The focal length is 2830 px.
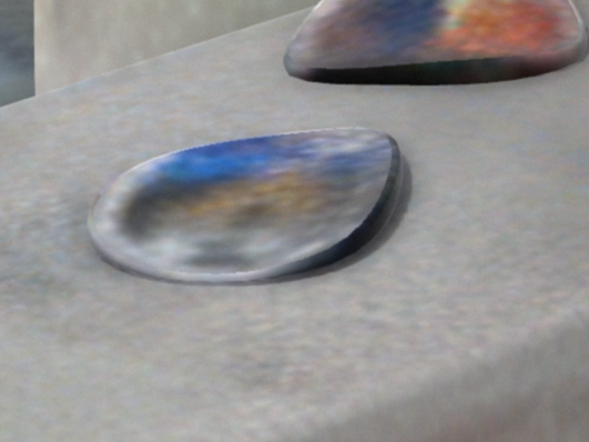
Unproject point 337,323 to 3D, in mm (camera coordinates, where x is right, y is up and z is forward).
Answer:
(7, -17, 480)

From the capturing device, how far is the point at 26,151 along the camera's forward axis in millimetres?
555

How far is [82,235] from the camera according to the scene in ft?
1.706

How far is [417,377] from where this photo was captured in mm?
462

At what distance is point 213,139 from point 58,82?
6.87 inches

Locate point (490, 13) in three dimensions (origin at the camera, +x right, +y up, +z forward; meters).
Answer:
(0.040, 0.042, 0.579)

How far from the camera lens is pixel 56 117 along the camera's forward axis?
56.9 centimetres

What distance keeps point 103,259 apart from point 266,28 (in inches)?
4.08

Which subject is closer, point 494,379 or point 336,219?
point 494,379

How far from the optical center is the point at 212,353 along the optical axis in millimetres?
475

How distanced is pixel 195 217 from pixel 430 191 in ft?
0.143

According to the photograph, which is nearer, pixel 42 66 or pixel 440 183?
pixel 440 183

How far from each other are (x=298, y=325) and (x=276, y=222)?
0.116 ft

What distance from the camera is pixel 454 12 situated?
58.1 cm

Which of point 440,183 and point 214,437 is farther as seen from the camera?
point 440,183

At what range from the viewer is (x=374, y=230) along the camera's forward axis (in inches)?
19.85

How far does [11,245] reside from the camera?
519mm
